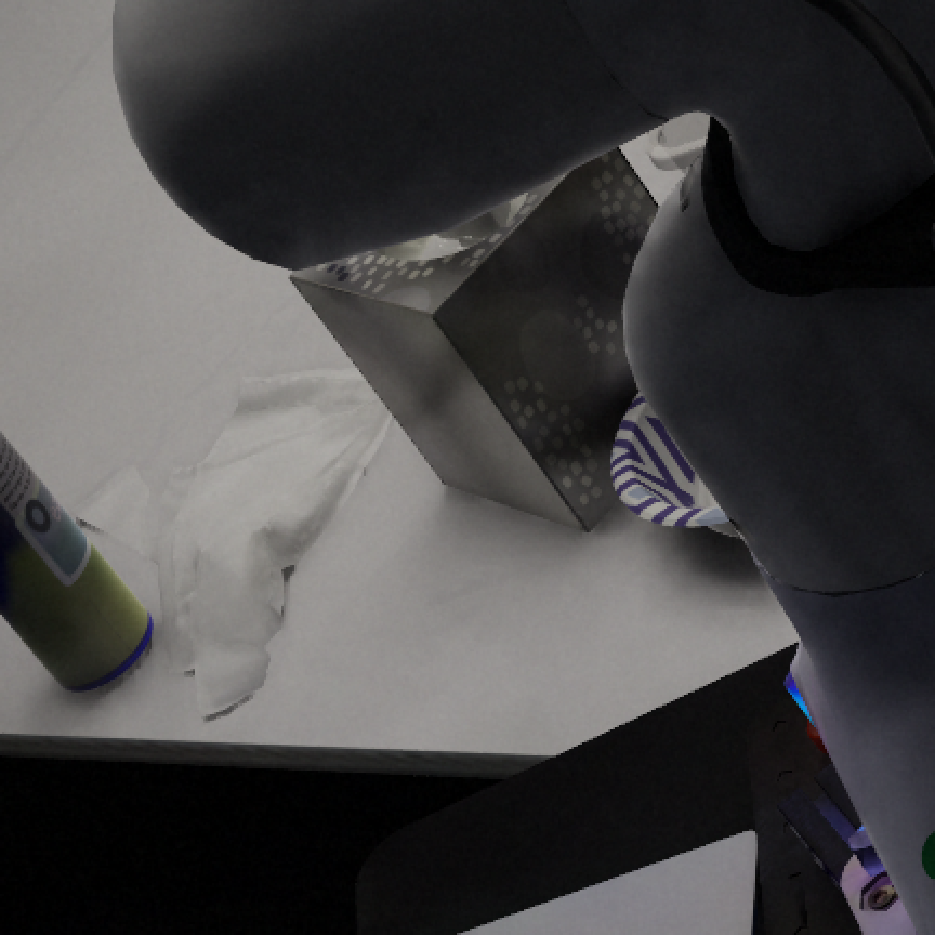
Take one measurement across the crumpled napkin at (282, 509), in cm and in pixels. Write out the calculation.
Real size ≈ 12.8 cm
Edge pixels: (160, 602), (387, 430)
Apparent size = sqrt((387 - 160)^2 + (602 - 430)^2) = 285 px
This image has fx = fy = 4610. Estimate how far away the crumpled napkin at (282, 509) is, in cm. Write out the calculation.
Depth = focal length * real size / apparent size = 4610 * 12.8 / 285 = 207.0 cm
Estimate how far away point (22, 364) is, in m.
2.313
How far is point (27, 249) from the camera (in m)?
2.401
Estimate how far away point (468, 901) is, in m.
1.561
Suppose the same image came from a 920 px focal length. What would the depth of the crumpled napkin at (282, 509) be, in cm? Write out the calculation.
Depth = focal length * real size / apparent size = 920 * 12.8 / 285 = 41.3 cm
